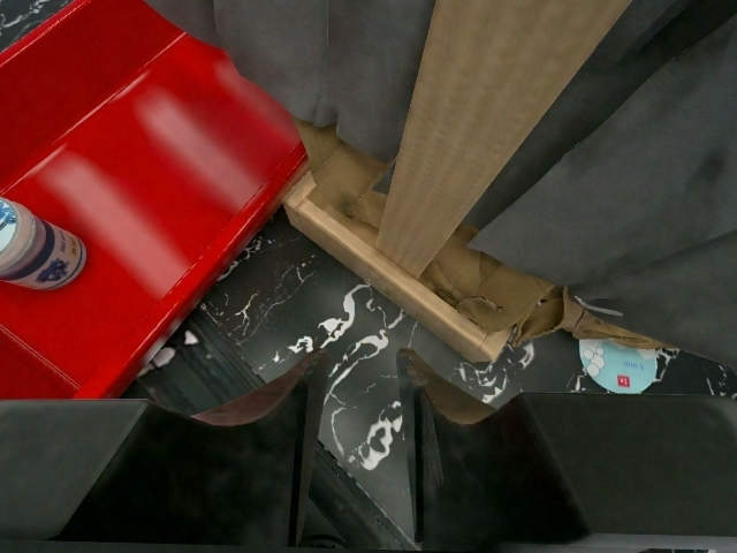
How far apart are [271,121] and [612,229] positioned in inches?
14.21

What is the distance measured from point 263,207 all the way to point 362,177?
0.310 feet

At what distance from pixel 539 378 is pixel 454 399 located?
0.939ft

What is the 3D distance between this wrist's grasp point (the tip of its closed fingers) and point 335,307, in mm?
189

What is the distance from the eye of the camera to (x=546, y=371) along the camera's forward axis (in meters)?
0.32

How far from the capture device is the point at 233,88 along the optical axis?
0.39 metres

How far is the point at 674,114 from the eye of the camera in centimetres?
10.0

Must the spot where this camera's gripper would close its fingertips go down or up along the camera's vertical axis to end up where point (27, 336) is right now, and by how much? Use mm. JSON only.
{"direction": "down", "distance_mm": 28}

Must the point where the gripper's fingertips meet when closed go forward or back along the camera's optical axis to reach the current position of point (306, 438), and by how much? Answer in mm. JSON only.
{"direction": "back", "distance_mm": 36}

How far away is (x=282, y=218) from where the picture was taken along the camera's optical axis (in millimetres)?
350

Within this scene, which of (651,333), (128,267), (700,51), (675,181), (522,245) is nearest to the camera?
(700,51)

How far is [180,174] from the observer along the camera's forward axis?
13.91 inches

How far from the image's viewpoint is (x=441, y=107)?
0.12 m

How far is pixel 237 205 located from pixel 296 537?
1.045 feet

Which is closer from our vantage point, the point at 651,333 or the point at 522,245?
the point at 651,333

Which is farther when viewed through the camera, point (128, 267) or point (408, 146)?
point (128, 267)

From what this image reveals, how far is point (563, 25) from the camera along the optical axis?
0.08 m

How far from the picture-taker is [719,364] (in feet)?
1.09

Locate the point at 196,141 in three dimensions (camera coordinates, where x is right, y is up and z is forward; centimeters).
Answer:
(-19.7, 15.5, 36.6)

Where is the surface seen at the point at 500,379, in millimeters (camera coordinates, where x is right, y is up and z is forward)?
(130, -102, 315)

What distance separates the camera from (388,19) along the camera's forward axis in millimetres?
142

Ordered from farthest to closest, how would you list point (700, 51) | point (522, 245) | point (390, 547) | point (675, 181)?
point (390, 547)
point (522, 245)
point (675, 181)
point (700, 51)

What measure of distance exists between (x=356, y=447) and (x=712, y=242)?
0.28 metres

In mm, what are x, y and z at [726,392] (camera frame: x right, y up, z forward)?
(363, -118, 325)

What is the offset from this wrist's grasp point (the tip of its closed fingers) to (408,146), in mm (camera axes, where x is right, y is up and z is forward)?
(21, 91, 15)

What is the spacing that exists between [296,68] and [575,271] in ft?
0.75
